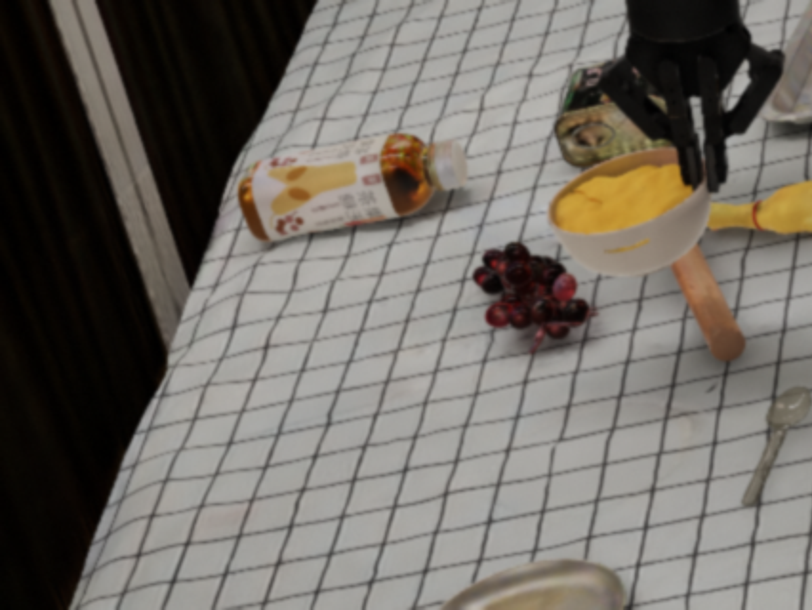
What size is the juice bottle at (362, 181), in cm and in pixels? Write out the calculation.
Actual size ~ 16.3 cm
Edge pixels: (240, 206), (434, 167)
Size in pixels = sqrt((434 - 240)**2 + (206 - 167)**2) = 198 px
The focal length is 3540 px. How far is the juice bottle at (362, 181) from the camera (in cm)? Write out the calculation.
Distance from the camera = focal length * actual size / size in pixels = 3540 * 16.3 / 198 = 291.4 cm
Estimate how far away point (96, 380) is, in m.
3.370
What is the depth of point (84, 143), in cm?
329.7
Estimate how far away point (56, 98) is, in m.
3.265
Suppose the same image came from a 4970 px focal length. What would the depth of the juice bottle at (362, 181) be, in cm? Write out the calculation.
Distance from the camera = focal length * actual size / size in pixels = 4970 * 16.3 / 198 = 409.1 cm
